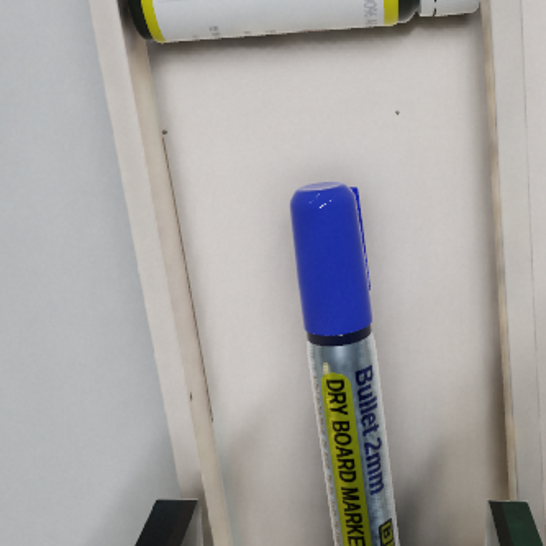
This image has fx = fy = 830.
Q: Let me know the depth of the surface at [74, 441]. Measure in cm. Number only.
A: 24.6
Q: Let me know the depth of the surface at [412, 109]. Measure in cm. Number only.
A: 20.7
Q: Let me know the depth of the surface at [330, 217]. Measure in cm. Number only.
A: 19.8
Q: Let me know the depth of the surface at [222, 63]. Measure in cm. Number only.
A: 20.9
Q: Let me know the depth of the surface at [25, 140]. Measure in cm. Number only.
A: 22.2
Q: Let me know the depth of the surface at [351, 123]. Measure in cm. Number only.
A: 21.0
